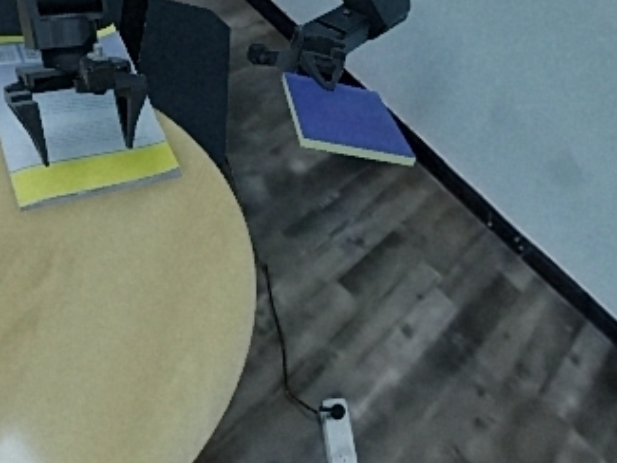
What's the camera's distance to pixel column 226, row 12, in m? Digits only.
2.08

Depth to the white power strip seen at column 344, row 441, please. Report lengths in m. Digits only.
1.40

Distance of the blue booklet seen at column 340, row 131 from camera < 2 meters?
Yes

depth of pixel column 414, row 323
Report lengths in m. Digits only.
1.65

